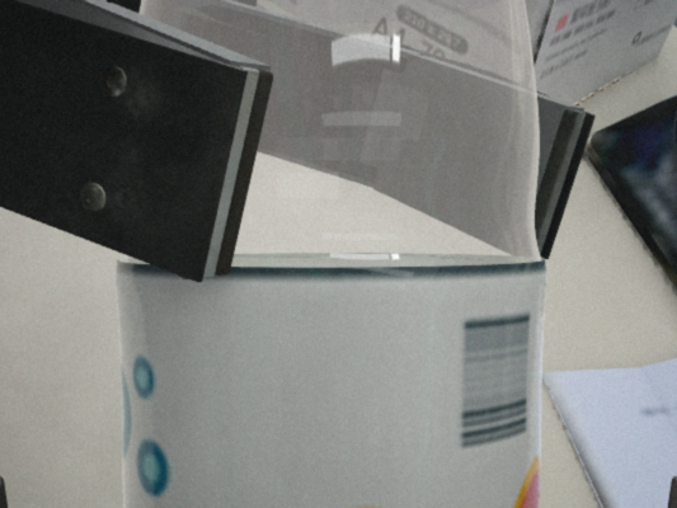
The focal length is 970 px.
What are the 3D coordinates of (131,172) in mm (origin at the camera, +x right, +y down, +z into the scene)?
(-25, -10, 116)

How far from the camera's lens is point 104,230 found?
119mm

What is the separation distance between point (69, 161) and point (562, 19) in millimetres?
542

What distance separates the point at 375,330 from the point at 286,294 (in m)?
0.012

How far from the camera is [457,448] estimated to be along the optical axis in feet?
0.415

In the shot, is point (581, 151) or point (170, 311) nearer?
point (170, 311)

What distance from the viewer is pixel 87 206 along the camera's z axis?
11.9cm

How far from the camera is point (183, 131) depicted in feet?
0.370

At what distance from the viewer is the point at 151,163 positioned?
115 mm

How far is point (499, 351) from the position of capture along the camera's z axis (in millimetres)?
130

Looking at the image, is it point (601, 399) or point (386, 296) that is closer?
point (386, 296)

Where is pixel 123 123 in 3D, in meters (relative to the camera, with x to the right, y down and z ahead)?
(-0.026, -0.016, 0.115)

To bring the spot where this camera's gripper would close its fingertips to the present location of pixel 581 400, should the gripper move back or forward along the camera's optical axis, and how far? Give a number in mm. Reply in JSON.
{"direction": "forward", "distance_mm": 337}

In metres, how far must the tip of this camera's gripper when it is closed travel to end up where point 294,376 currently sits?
0.044

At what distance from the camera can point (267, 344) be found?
4.79 inches

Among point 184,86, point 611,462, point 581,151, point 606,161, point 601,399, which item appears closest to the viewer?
point 184,86

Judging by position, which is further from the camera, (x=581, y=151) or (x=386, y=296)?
(x=581, y=151)

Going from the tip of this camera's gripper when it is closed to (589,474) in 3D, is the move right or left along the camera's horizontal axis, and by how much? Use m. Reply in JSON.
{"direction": "right", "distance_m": 0.120}

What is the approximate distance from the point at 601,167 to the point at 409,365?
0.564 meters

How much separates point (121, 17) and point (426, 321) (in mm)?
56

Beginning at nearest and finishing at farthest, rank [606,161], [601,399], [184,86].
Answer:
1. [184,86]
2. [601,399]
3. [606,161]

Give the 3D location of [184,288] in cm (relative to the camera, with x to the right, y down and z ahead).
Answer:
(-2.0, 0.5, 12.6)

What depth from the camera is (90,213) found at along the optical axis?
0.120 m

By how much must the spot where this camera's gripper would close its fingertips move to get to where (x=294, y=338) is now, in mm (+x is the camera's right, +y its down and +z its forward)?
(-5, -27, -38)

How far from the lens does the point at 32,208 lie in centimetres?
12.3
